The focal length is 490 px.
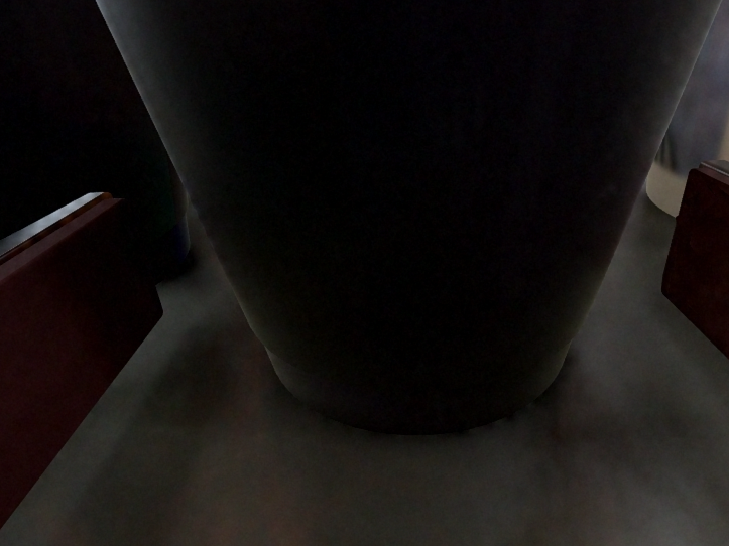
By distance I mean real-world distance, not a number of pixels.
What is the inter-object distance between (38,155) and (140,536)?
64 millimetres

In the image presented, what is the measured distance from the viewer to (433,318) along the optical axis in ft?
0.18

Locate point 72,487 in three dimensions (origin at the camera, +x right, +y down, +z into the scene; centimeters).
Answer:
(-4.1, 3.0, 7.0)

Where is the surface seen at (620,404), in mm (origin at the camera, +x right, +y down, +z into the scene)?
(40, 20, 73)

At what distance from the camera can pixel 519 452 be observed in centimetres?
6.7

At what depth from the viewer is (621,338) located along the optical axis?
3.40 inches

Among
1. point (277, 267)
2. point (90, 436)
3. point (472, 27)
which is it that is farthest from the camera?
point (90, 436)

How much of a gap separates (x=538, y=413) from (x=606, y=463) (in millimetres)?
12

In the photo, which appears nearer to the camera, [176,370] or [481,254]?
[481,254]

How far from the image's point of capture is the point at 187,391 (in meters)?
0.08

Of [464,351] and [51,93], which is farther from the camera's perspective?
[51,93]

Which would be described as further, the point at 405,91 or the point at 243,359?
the point at 243,359

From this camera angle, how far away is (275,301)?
2.40 inches

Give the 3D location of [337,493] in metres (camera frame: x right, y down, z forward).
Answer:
(-0.004, 0.029, 0.065)

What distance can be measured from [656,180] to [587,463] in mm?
98

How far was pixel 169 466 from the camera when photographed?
0.233 ft

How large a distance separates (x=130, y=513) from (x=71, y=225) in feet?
0.13

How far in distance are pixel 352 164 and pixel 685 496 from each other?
2.32 inches

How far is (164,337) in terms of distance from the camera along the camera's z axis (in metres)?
0.10

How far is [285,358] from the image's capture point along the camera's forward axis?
0.07 meters

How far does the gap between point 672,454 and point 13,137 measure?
0.367 ft

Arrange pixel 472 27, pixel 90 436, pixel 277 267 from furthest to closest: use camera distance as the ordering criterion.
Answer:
pixel 90 436
pixel 277 267
pixel 472 27

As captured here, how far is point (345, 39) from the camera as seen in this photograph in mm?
37
